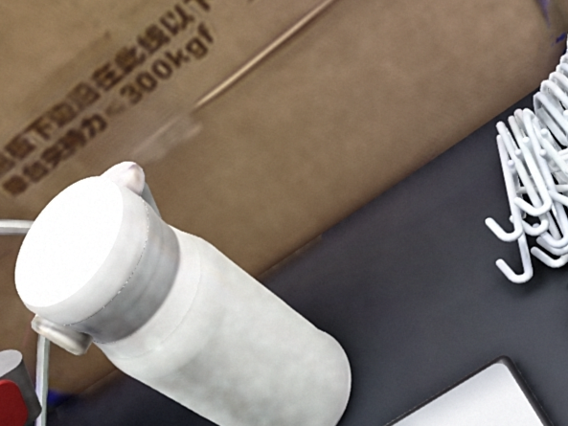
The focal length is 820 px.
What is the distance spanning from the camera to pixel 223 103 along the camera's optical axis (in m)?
0.396

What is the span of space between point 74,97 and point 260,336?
0.451 ft

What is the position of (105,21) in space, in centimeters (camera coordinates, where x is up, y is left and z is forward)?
(8.2, 7.6, 35.0)

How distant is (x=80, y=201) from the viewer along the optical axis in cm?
31.8

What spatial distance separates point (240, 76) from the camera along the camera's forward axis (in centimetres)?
38.8

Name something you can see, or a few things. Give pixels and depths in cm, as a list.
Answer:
- white cord (1,227): 37.7 cm
- white wire hook (510,173): 38.1 cm
- white thermos bottle (294,382): 37.2 cm

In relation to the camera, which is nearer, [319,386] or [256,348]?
[256,348]

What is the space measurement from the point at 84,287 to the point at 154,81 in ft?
0.401

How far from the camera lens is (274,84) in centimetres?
39.6

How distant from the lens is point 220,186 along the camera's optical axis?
430mm

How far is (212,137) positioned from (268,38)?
58 mm

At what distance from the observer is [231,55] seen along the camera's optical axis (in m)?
0.379

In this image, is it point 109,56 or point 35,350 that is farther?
point 35,350

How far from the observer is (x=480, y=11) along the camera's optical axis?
0.400m

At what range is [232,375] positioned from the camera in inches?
13.65

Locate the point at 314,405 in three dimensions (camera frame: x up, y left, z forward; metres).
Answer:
(-0.090, -0.014, 0.386)

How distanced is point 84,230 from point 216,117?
0.380ft

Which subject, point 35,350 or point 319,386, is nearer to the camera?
point 319,386
